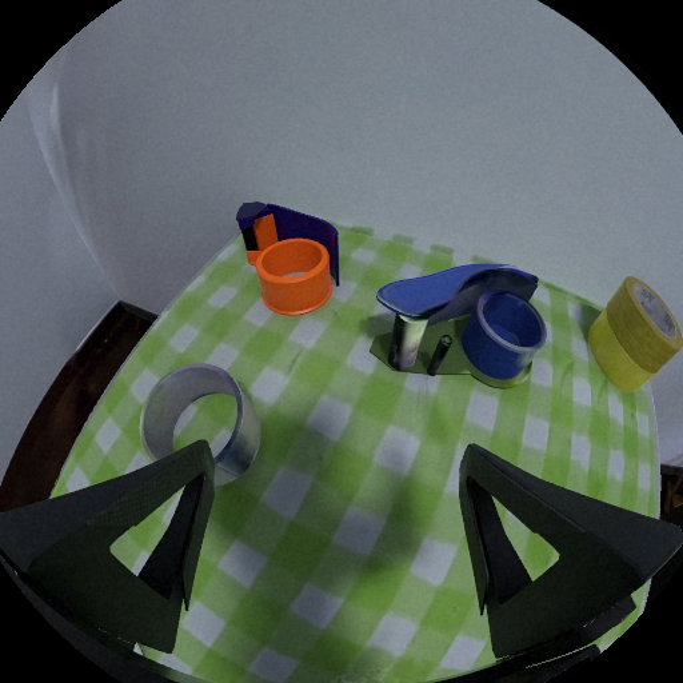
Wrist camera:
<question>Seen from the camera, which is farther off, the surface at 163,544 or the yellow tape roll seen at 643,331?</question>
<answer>yellow tape roll seen at 643,331</answer>
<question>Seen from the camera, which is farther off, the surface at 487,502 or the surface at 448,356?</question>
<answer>surface at 448,356</answer>
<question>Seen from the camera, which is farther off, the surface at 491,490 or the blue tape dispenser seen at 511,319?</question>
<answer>blue tape dispenser seen at 511,319</answer>
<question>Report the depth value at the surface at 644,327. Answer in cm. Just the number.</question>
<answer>15.8</answer>
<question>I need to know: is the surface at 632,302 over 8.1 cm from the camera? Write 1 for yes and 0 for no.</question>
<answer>1</answer>
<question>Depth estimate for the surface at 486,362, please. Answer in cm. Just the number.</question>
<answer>21.6</answer>
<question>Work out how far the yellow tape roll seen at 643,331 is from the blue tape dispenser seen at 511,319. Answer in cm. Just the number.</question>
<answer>15.5</answer>
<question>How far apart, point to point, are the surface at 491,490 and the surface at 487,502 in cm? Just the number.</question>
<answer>1.5</answer>
